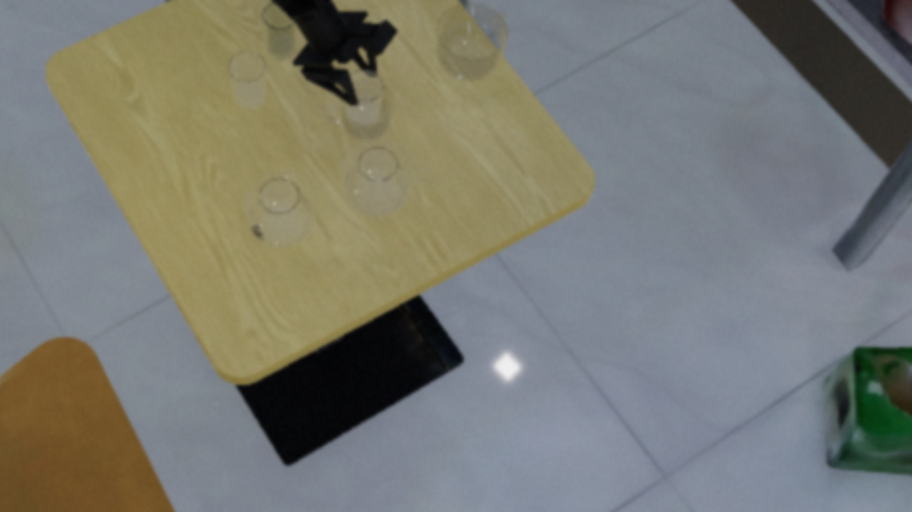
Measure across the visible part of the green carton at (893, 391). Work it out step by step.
Real span ≈ 24.0 cm
Opposite edges: (893, 347), (893, 473)
Span in pixels = 473 − 347 = 126 px
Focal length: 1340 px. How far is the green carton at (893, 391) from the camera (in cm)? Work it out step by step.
Distance = focal length × real span ÷ span in pixels = 1340 × 24.0 ÷ 126 = 255.2 cm
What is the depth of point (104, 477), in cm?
201.9
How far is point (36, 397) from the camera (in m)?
2.079
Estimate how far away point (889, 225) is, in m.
2.509
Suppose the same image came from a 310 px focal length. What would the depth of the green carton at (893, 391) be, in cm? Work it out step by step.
Distance = focal length × real span ÷ span in pixels = 310 × 24.0 ÷ 126 = 59.0 cm
